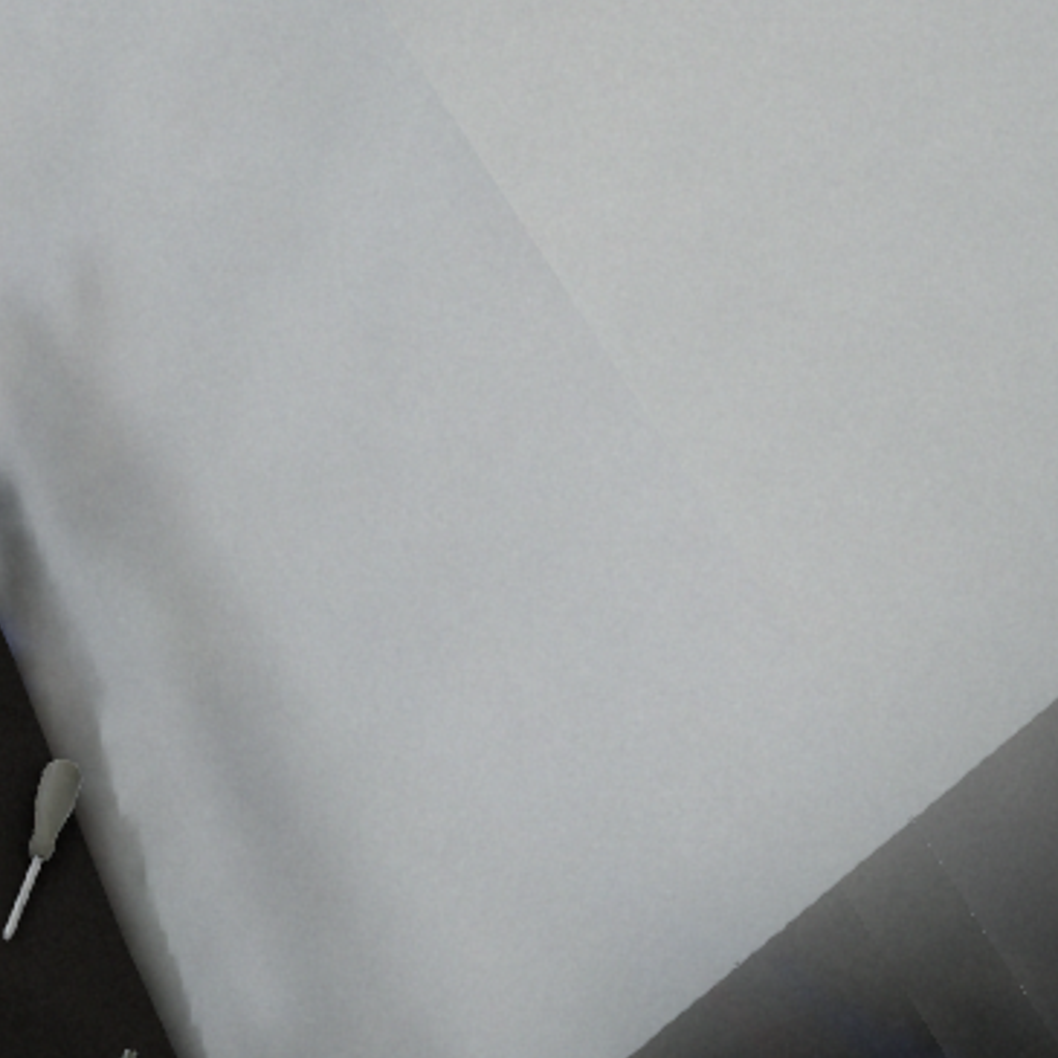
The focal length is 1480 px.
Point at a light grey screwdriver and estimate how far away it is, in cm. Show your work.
Position in the image: (59, 804)
Edge pixels: (9, 936), (68, 759)
Size in the image = √((68 - 9)² + (936 - 759)²) = 187 px
Real size ≈ 13.2 cm
Depth = focal length × real size / size in the image = 1480 × 13.2 / 187 = 104.5 cm
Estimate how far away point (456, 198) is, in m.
0.70
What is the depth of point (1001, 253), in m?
0.50
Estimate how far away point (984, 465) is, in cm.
52.0
